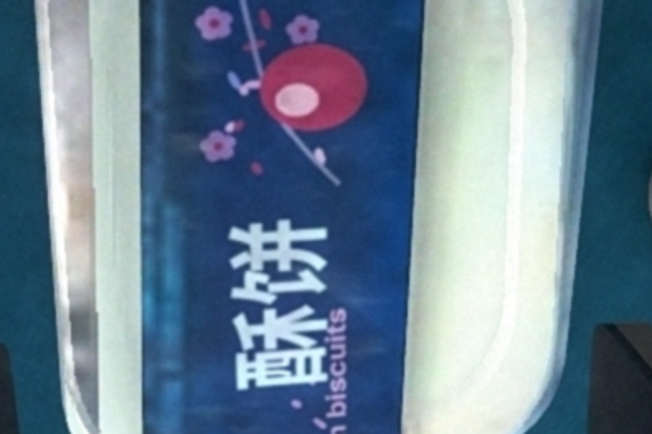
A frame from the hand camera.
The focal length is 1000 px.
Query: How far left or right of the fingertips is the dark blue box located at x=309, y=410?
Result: For the dark blue box located at x=309, y=410: 0.3 cm to the right.
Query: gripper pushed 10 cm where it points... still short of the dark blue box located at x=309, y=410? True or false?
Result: false
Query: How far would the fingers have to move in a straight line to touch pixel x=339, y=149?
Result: Distance is 6.9 cm.
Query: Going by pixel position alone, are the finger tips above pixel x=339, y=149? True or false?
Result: False.
